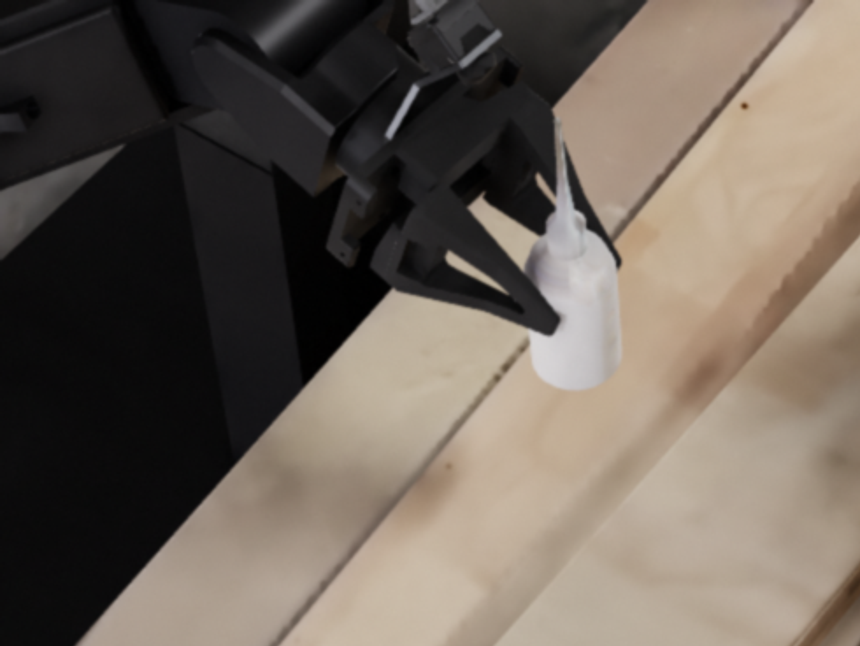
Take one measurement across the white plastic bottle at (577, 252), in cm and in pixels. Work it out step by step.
True size ≈ 3.4 cm
Edge pixels: (528, 257), (608, 250)
Size in pixels = √((608 - 528)² + (257 - 250)²) = 80 px
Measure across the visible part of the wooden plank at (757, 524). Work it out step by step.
True size ≈ 10.5 cm
Edge pixels: (668, 451), (852, 602)
Size in pixels = √((852 - 668)² + (602 - 451)²) = 238 px
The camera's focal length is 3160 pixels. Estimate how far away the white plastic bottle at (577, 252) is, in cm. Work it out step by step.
Depth = focal length · true size / size in pixels = 3160 · 3.4 / 80 = 134.3 cm
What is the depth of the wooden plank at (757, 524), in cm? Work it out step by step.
Depth = focal length · true size / size in pixels = 3160 · 10.5 / 238 = 139.4 cm
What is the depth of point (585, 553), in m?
1.332
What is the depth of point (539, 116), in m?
1.354
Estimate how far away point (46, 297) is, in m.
2.332
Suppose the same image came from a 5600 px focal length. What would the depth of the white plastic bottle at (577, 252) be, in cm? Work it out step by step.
Depth = focal length · true size / size in pixels = 5600 · 3.4 / 80 = 238.0 cm
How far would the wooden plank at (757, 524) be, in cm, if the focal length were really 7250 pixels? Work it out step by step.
Depth = focal length · true size / size in pixels = 7250 · 10.5 / 238 = 319.9 cm
